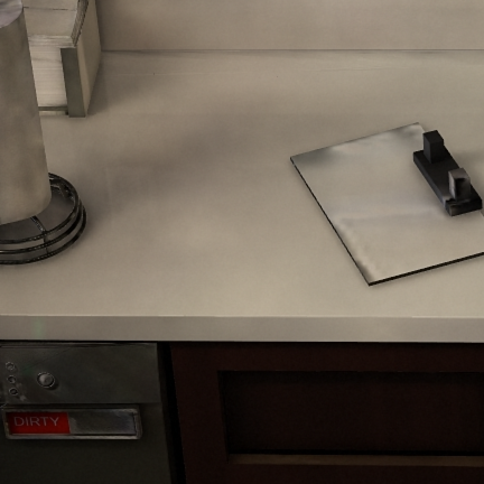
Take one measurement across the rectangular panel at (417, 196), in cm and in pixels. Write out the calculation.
Physical size ~ 18.6 cm
Edge pixels: (328, 221), (470, 183)
Size in the image = sqrt((470 - 328)**2 + (221 - 183)**2) = 147 px
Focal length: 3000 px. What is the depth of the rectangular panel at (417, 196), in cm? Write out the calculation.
Distance from the camera = focal length * physical size / size in the image = 3000 * 18.6 / 147 = 379.6 cm
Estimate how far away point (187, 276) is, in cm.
371.8
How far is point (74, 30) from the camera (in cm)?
396.1
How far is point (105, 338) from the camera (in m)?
3.683
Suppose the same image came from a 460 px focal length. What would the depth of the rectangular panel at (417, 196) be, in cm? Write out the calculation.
Distance from the camera = focal length * physical size / size in the image = 460 * 18.6 / 147 = 58.2 cm
